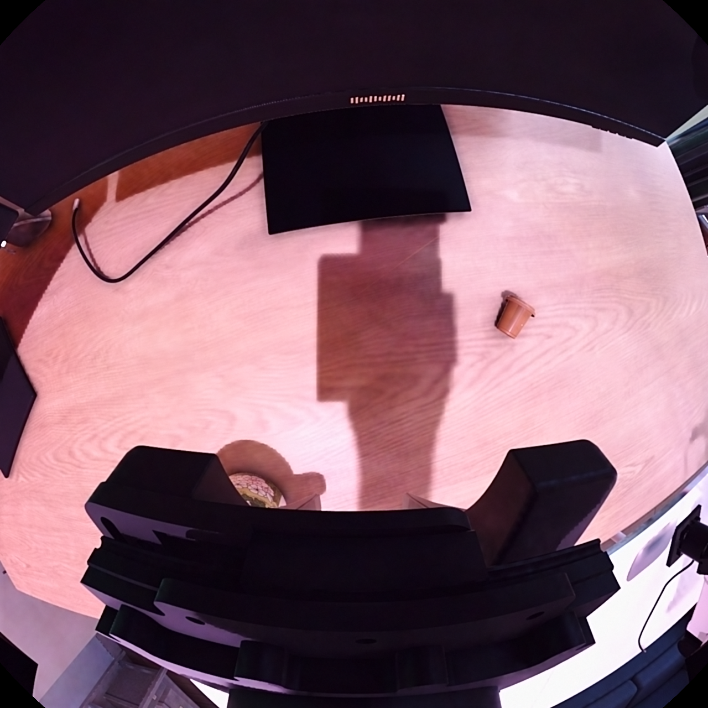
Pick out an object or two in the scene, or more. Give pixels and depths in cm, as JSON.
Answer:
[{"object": "brown coffee capsule", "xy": [512, 315], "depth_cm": 24.4}, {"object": "black cable", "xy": [213, 196], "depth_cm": 21.4}]

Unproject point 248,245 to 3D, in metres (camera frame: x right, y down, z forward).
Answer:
(-0.093, -0.095, 0.262)

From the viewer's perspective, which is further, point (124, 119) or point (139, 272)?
point (139, 272)

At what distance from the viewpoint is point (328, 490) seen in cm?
27.0

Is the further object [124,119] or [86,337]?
[86,337]

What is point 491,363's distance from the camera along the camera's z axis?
10.53 inches

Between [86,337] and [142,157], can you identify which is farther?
[86,337]

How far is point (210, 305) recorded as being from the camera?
0.865 ft

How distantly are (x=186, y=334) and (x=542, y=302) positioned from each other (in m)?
0.329

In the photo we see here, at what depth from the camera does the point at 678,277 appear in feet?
0.876

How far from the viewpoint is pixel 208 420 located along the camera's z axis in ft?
0.875

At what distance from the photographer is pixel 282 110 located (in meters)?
0.147

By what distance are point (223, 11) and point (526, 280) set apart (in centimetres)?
29.8

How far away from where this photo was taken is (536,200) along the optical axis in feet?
0.863

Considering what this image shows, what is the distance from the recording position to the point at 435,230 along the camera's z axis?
263 millimetres

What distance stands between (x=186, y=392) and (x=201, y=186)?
19.7 centimetres

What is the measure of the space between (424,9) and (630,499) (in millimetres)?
506

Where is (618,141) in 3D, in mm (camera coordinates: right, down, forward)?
(353, -283, 261)
